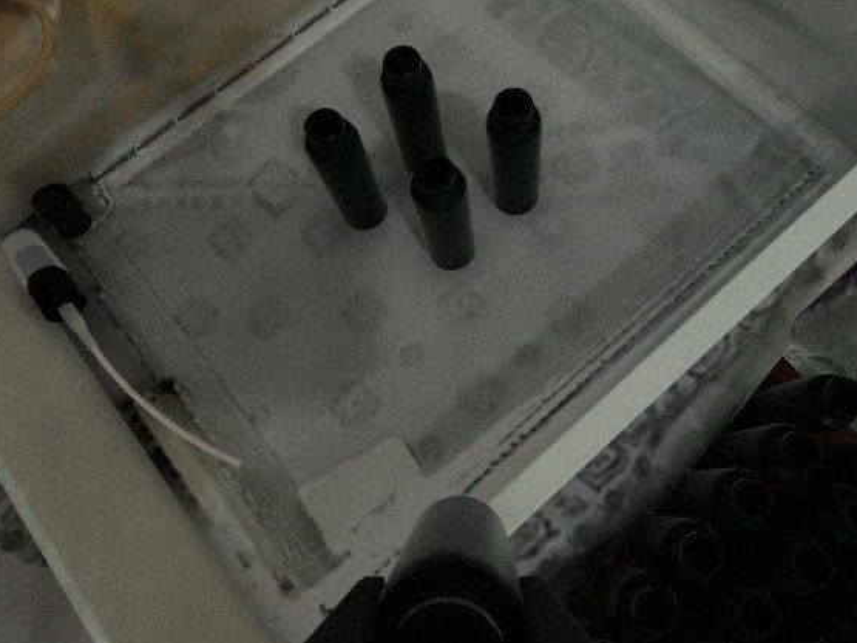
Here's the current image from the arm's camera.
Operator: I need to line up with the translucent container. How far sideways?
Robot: 165 millimeters to the left.
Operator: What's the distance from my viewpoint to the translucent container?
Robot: Around 268 millimeters.
